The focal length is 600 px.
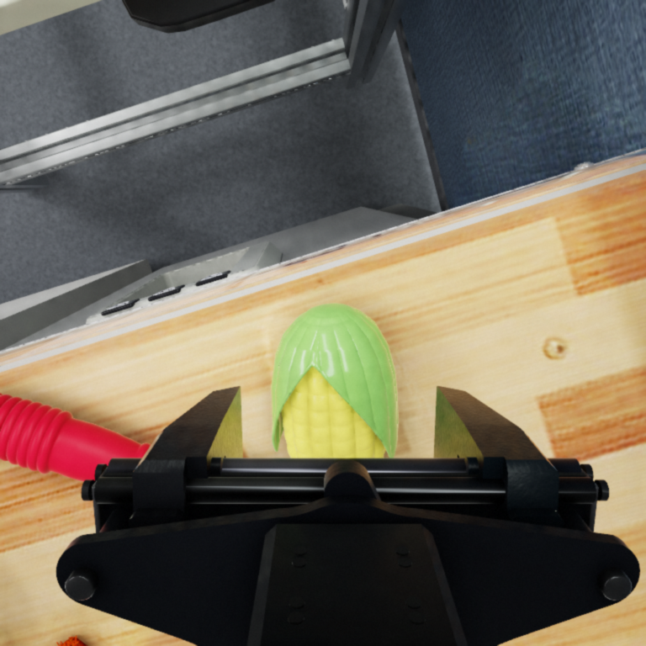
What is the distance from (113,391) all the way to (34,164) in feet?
2.158

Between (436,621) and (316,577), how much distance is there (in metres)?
0.018

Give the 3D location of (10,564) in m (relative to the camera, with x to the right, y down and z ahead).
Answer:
(-0.125, 0.097, 0.239)

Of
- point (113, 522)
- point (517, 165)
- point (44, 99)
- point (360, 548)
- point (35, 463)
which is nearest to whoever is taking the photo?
point (360, 548)

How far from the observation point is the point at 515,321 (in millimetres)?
216

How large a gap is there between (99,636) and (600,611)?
0.677 ft

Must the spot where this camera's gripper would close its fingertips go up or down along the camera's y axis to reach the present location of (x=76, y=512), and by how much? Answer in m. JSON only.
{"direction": "down", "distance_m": 0.044}

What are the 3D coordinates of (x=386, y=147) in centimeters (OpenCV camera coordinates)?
(9.7, -26.9, 91.4)

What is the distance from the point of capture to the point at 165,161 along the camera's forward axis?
919mm

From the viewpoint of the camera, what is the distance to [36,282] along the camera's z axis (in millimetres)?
961

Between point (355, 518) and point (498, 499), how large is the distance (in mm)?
33

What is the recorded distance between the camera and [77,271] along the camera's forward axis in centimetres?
95.7

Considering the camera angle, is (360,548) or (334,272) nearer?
(360,548)

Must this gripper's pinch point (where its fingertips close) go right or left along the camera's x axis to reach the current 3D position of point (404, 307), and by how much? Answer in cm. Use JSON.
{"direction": "right", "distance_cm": 2.5}

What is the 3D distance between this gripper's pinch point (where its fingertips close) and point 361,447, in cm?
2.8

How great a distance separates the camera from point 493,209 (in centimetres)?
20.7

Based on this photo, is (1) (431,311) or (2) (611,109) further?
(2) (611,109)

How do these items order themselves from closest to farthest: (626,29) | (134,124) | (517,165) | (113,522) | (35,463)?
(113,522), (35,463), (626,29), (517,165), (134,124)

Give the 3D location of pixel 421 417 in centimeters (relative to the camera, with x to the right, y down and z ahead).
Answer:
(3.7, 3.6, 22.5)

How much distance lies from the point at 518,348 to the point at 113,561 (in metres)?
0.160

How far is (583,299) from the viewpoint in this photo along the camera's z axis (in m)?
0.214

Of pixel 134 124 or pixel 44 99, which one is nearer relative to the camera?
pixel 134 124

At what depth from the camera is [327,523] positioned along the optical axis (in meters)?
0.103

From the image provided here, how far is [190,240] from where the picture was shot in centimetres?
94.6

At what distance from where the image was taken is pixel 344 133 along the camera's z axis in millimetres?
909

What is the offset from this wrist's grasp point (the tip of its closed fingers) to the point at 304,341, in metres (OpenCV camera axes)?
(-0.010, -0.024, 0.015)

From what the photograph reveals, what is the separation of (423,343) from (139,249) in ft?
2.662
